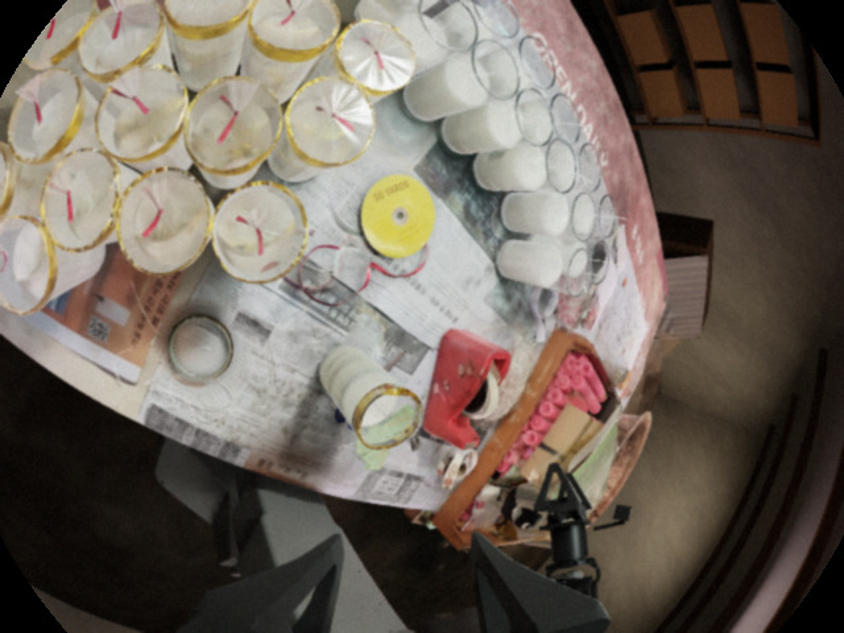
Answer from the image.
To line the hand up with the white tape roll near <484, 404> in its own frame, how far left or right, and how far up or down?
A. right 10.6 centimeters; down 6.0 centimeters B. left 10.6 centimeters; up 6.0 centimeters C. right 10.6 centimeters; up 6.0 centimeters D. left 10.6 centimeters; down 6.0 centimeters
A
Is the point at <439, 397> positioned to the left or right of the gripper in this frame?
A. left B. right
B
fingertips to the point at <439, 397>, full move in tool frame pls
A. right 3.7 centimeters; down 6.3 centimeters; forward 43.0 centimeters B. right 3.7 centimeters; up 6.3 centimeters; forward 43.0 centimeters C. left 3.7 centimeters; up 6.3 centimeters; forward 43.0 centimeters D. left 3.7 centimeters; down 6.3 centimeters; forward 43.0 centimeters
A
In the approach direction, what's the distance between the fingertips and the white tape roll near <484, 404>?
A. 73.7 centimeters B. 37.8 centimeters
B
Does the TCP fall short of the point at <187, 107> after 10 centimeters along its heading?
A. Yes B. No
B
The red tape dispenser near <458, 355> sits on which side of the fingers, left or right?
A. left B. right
B
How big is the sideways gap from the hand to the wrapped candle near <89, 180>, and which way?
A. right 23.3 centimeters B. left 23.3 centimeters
B
